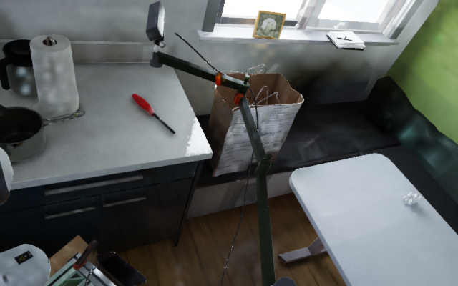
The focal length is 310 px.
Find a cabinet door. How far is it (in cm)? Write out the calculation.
Position in the image: (122, 232)
Endpoints: (100, 225), (184, 209)
Apparent span = sqrt((184 - 100)^2 + (225 - 209)^2) = 86 px
True span: about 40.0 cm
Depth = focal length * true span / apparent span = 310 * 40.0 / 86 = 144.2 cm
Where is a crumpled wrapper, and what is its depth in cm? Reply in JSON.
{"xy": [411, 198], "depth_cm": 159.0}
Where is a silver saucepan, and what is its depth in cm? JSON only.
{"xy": [30, 130], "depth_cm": 110.9}
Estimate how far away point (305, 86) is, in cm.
228.0
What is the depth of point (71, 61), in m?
1.075
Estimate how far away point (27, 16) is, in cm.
122.9
